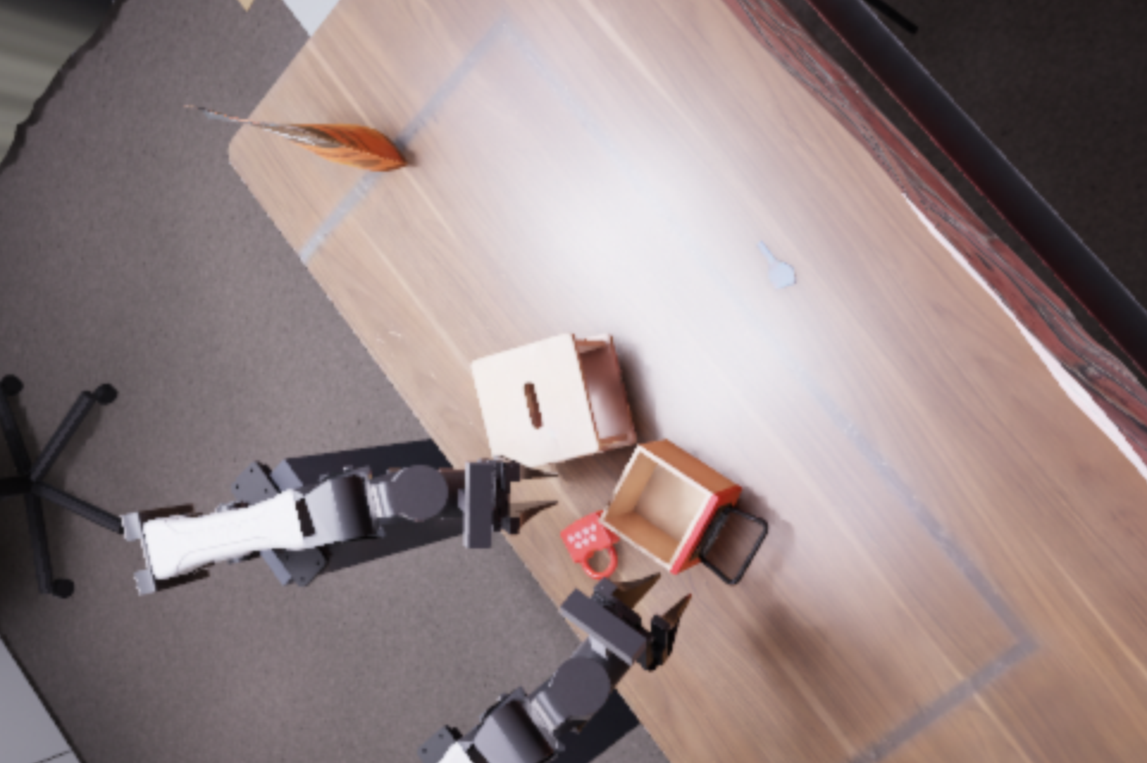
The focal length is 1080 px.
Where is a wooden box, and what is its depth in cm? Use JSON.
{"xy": [590, 416], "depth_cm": 130.9}
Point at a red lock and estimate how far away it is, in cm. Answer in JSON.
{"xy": [580, 537], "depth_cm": 142.6}
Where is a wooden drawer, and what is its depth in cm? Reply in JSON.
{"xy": [659, 487], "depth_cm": 140.4}
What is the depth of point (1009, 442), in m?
1.24
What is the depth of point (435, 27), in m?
1.46
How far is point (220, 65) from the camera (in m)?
2.69
